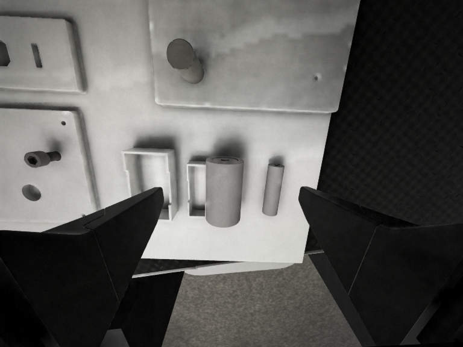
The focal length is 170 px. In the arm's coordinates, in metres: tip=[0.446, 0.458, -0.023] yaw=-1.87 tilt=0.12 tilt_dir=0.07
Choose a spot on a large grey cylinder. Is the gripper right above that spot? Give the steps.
Large grey cylinder: at (230, 173)
Spot straight below the gripper: (232, 179)
Offset right in the picture ≈ -0.001 m
Offset up in the picture ≈ 0.005 m
Picture right, in the arm's axes = (cos(yaw), sin(yaw)) = (cos(-1.87), sin(-1.87)) = (-0.295, -0.956)
Picture up, in the arm's axes = (-sin(yaw), cos(yaw)) = (0.956, -0.295)
Move = offset right * picture right + offset up * picture up = -0.001 * (-0.295, -0.956) + 0.005 * (0.956, -0.295) = (0.005, -0.001) m
Goal = tip + move = (0.446, 0.458) + (0.005, -0.001) = (0.451, 0.457) m
Distance to move = sqrt(0.005^2 + (-0.001)^2) = 0.005 m
Lined up (within 0.02 m)? 0.005 < 0.02, so yes
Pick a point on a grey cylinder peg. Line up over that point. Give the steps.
Grey cylinder peg: at (191, 67)
Spot straight below the gripper: (232, 179)
Offset right in the picture ≈ -0.025 m
Offset up in the picture ≈ 0.076 m
Picture right, in the arm's axes = (cos(yaw), sin(yaw)) = (cos(-1.87), sin(-1.87)) = (-0.295, -0.956)
Picture up, in the arm's axes = (-sin(yaw), cos(yaw)) = (0.956, -0.295)
Move = offset right * picture right + offset up * picture up = -0.025 * (-0.295, -0.956) + 0.076 * (0.956, -0.295) = (0.080, 0.001) m
Goal = tip + move = (0.446, 0.458) + (0.080, 0.001) = (0.526, 0.459) m
Distance to move = sqrt(0.080^2 + 0.001^2) = 0.080 m
Lined up before moving (within 0.02 m)? 0.080 >= 0.02, so no
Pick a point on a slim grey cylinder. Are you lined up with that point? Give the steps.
Slim grey cylinder: at (270, 197)
Spot straight below the gripper: (232, 179)
Offset right in the picture ≈ 0.036 m
Offset up in the picture ≈ -0.023 m
Picture right, in the arm's axes = (cos(yaw), sin(yaw)) = (cos(-1.87), sin(-1.87)) = (-0.295, -0.956)
Picture up, in the arm's axes = (-sin(yaw), cos(yaw)) = (0.956, -0.295)
Move = offset right * picture right + offset up * picture up = 0.036 * (-0.295, -0.956) + (-0.023) * (0.956, -0.295) = (-0.033, -0.028) m
Goal = tip + move = (0.446, 0.458) + (-0.033, -0.028) = (0.413, 0.430) m
Distance to move = sqrt((-0.033)^2 + (-0.028)^2) = 0.043 m
Lined up (within 0.02 m)? 0.043 >= 0.02, so no
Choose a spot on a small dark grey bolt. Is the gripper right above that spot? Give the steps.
Small dark grey bolt: at (41, 156)
Spot straight below the gripper: (232, 179)
Offset right in the picture ≈ -0.154 m
Offset up in the picture ≈ 0.015 m
Picture right, in the arm's axes = (cos(yaw), sin(yaw)) = (cos(-1.87), sin(-1.87)) = (-0.295, -0.956)
Picture up, in the arm's axes = (-sin(yaw), cos(yaw)) = (0.956, -0.295)
Move = offset right * picture right + offset up * picture up = -0.154 * (-0.295, -0.956) + 0.015 * (0.956, -0.295) = (0.060, 0.143) m
Goal = tip + move = (0.446, 0.458) + (0.060, 0.143) = (0.506, 0.601) m
Distance to move = sqrt(0.060^2 + 0.143^2) = 0.155 m
Lined up (within 0.02 m)? 0.155 >= 0.02, so no
